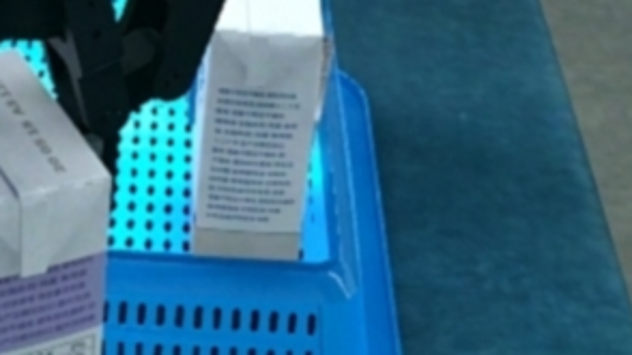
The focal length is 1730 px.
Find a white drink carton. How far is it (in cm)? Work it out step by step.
Position in the image: (284, 50)
Edges: (196, 94), (319, 115)
Span in pixels = √((319 - 196)² + (115 - 94)²) = 125 px
Actual span ≈ 4.8 cm
Depth = focal length · actual span / span in pixels = 1730 · 4.8 / 125 = 66.4 cm
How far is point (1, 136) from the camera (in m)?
0.432
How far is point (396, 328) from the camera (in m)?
0.797
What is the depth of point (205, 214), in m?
0.669
